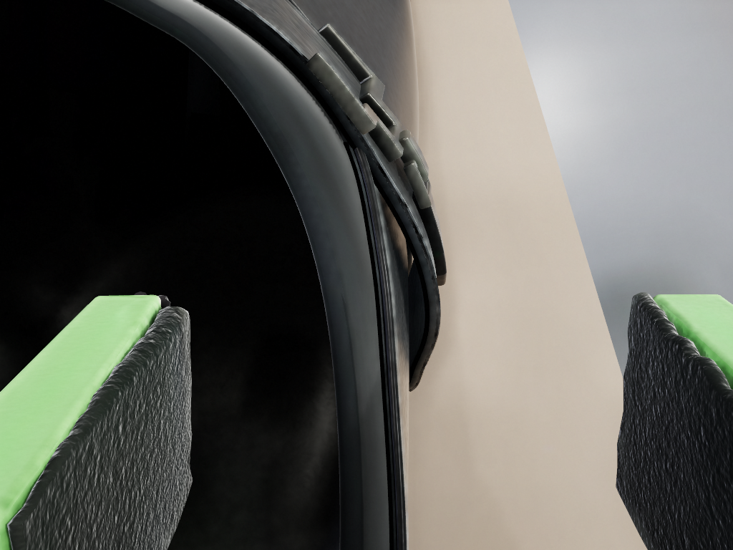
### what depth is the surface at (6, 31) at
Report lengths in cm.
Looks like 15.5 cm.

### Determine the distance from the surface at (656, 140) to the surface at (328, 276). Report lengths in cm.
That's roughly 126.6 cm.

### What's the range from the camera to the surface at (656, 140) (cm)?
Around 123.2 cm.

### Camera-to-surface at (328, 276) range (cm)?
Around 8.0 cm.

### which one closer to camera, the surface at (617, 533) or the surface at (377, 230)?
The surface at (377, 230) is nearer.

